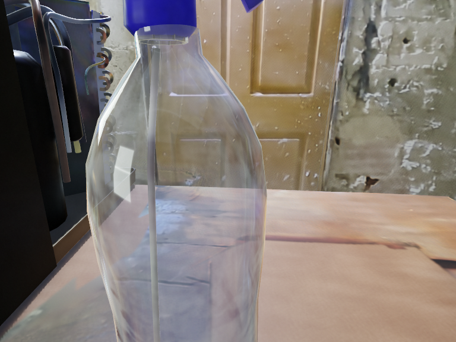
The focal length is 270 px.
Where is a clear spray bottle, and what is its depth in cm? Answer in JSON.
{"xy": [189, 151], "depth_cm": 8.8}
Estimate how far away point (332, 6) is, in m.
1.154
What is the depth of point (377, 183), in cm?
138.6
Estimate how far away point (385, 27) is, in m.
1.161
